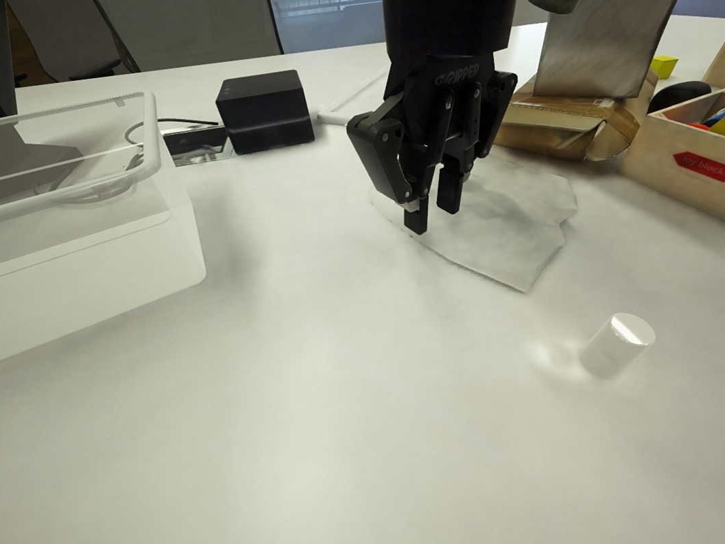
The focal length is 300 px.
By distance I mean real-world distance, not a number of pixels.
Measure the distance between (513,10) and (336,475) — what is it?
0.26 meters

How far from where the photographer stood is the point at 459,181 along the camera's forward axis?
242 millimetres

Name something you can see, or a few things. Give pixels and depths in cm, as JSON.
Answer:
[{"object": "small translucent cylinder", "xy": [613, 348], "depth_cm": 16.3}, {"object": "black box", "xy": [266, 115], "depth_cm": 42.8}]

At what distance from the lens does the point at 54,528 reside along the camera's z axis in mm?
166

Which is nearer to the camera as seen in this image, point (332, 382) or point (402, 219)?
point (332, 382)

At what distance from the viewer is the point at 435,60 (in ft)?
0.52

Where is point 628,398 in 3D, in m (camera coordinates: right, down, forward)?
(0.158, 0.075, 0.172)

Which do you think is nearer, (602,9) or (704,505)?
(704,505)

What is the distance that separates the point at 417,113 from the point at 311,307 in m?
0.16

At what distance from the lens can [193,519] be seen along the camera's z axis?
0.16m

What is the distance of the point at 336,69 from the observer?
74.8 cm

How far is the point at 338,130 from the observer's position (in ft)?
1.60

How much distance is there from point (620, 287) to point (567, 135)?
213mm

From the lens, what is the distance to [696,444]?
6.03 inches

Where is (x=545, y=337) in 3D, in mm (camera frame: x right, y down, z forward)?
(127, 45, 205)

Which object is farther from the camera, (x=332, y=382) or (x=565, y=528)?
(x=332, y=382)

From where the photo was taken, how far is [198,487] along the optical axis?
17.0 centimetres

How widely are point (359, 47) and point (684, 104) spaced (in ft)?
2.79
